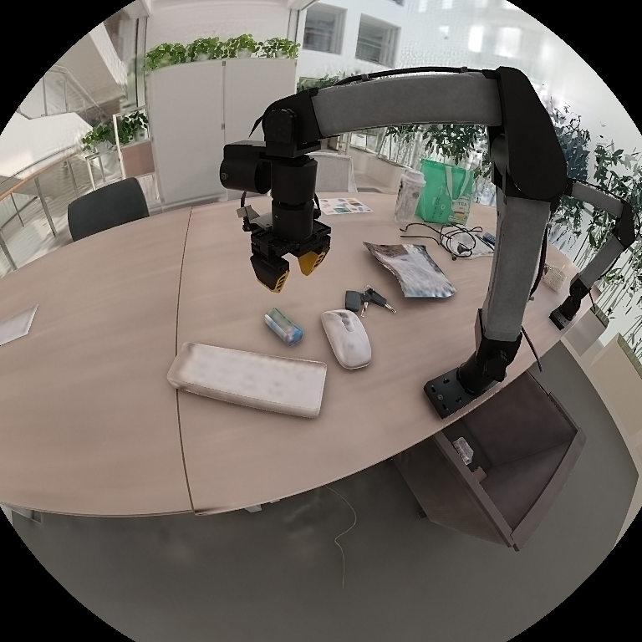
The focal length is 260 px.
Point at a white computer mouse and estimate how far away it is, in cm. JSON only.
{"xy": [341, 337], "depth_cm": 42.9}
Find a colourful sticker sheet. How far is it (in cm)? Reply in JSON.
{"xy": [325, 204], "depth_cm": 90.9}
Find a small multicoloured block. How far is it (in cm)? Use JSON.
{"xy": [277, 318], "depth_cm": 46.3}
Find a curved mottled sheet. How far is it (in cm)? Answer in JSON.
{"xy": [409, 264], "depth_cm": 61.5}
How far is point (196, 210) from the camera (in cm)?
82.3
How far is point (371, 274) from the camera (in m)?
0.623
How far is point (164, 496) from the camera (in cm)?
24.9
